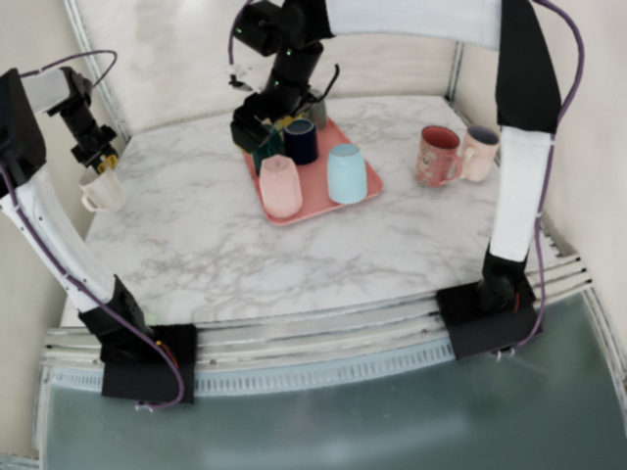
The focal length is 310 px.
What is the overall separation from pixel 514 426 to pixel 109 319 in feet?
2.09

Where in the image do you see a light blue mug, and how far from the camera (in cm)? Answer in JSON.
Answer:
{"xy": [347, 169], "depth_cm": 57.2}

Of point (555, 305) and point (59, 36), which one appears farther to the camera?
point (59, 36)

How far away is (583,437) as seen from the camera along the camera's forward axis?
298 millimetres

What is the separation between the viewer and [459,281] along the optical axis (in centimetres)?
51.7

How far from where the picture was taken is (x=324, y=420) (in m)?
0.39

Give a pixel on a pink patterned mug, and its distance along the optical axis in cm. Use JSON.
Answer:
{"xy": [427, 161], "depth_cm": 60.9}

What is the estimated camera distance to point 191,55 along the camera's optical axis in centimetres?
77.2

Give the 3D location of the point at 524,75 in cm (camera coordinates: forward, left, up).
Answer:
(19.0, -17.8, 13.4)

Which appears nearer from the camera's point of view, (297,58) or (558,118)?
(558,118)

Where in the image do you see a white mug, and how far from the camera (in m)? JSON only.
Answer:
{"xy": [108, 198], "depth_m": 0.578}

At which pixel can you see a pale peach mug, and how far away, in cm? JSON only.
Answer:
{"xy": [471, 148], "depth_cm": 59.1}

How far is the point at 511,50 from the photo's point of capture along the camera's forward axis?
18.2 cm

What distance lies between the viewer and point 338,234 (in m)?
0.60

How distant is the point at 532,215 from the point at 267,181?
1.450ft

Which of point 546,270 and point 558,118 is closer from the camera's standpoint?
point 558,118

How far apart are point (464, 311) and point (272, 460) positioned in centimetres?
38.4

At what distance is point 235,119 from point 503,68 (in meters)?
0.36

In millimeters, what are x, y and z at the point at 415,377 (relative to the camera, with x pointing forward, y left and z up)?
(422, -159, -222)

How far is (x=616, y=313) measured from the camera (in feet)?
1.33

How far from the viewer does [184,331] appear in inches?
18.36
